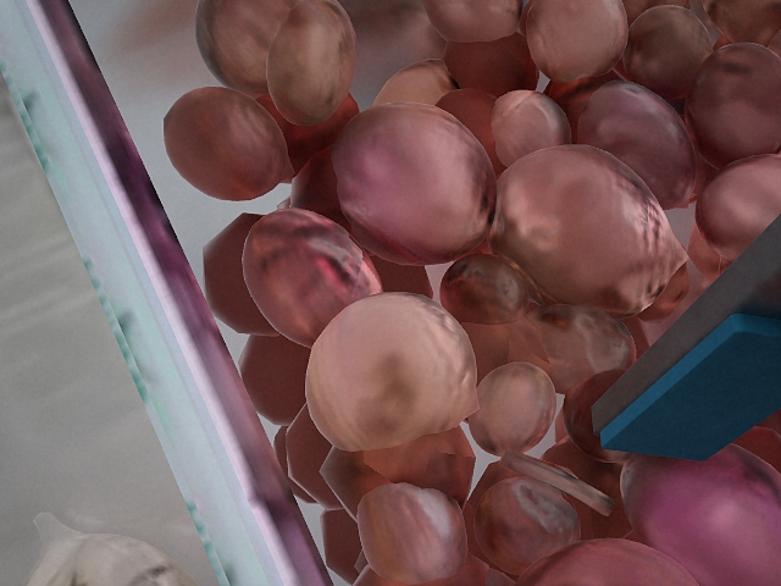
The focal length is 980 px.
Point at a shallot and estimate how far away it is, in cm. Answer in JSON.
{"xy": [388, 170], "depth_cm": 24.0}
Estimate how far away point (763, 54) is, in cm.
30.0
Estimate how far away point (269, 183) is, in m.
0.239
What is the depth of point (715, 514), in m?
0.217
